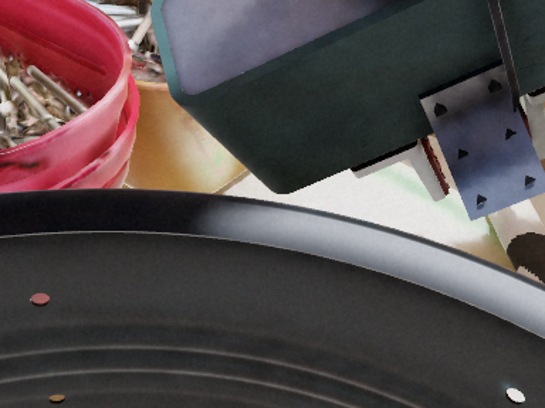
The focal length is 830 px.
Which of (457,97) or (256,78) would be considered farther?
(457,97)

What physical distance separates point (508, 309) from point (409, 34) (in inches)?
3.26

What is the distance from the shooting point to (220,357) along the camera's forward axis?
25.7 centimetres

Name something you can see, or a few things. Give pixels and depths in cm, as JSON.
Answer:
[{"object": "screw", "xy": [9, 104], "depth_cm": 34.1}]

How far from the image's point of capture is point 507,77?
0.253 metres

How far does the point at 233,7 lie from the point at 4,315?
111 mm

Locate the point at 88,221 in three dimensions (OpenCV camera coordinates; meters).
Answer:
(-0.046, 0.005, 0.210)

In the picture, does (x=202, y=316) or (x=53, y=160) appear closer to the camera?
(x=202, y=316)

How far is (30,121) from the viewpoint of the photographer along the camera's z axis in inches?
14.13

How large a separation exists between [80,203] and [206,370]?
0.250 ft

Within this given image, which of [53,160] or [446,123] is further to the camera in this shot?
[53,160]

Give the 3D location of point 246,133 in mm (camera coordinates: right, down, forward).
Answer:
(-8, -21, 256)

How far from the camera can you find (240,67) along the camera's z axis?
0.235 m

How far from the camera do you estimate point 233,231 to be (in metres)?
0.211

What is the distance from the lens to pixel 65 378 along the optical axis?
0.858 ft

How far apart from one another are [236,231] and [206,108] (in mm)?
45

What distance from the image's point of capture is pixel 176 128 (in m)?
0.375

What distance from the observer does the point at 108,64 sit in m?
0.359
